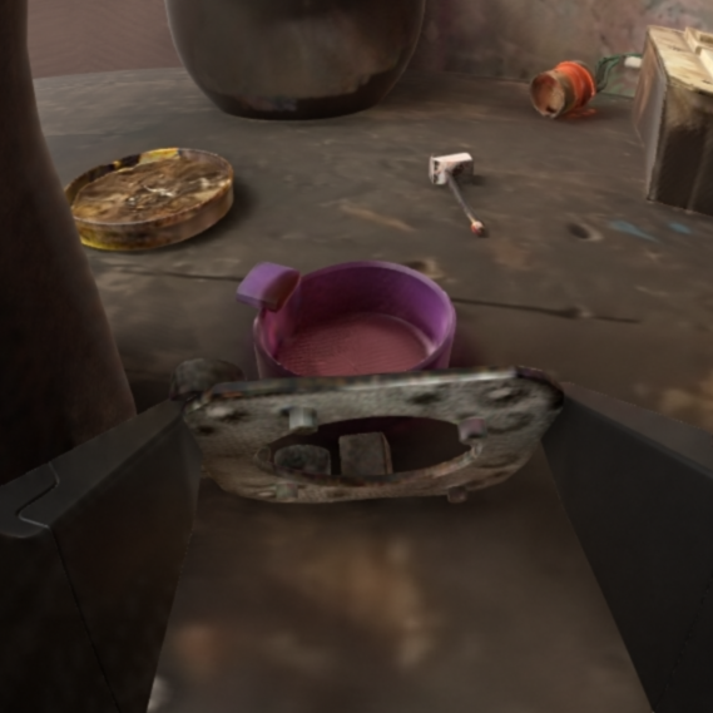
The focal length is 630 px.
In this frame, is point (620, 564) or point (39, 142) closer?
point (620, 564)

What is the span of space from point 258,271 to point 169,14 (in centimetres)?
22.6

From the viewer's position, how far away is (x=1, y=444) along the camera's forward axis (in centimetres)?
9.9

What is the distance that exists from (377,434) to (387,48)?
249 mm

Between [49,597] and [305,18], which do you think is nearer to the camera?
[49,597]

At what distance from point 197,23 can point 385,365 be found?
22.7cm

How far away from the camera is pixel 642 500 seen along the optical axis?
0.247ft

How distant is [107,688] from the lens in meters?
0.061

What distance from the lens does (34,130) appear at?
101 millimetres

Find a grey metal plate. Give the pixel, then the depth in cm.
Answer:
[257,417], 9.3 cm

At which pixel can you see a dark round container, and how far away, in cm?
(337, 5), 27.5 cm

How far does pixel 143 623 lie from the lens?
0.073 m

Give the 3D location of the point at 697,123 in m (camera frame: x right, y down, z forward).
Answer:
(0.147, -0.101, 0.234)

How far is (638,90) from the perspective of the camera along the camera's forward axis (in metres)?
0.348

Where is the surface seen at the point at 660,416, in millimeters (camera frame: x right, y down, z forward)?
(43, 9, 83)

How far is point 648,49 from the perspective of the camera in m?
0.320

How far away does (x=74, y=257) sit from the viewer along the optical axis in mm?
121
